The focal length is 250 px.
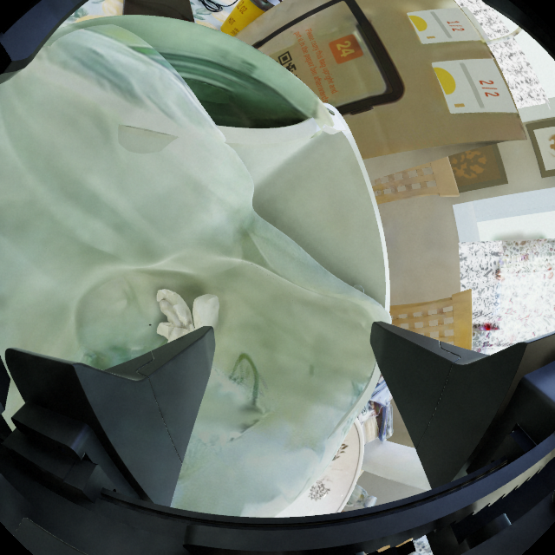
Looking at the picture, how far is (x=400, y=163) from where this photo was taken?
0.308m

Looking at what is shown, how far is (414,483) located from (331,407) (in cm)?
55.3

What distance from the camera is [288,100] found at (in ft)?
0.324

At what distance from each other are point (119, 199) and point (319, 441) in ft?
0.543

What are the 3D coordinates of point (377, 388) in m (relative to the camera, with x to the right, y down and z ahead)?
(0.231, 0.257, 0.518)

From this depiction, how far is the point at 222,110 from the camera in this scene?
97mm

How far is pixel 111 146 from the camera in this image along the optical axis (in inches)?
2.39

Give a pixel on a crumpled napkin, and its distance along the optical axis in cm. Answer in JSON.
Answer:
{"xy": [178, 323], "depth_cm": 24.7}

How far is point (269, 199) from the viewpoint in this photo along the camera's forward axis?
17.5cm

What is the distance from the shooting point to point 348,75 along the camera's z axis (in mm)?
231

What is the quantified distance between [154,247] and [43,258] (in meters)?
0.063

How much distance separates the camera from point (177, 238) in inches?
4.95

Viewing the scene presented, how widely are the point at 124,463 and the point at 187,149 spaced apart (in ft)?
0.286

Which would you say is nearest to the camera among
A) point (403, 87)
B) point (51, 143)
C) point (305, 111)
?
point (51, 143)

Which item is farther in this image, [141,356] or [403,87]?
[403,87]

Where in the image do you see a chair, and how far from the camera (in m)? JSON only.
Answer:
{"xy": [458, 325], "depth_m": 0.858}

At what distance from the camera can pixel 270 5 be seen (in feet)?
0.881

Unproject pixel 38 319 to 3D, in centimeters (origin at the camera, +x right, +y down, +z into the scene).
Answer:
(-14.0, 2.5, 10.1)

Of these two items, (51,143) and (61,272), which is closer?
(51,143)
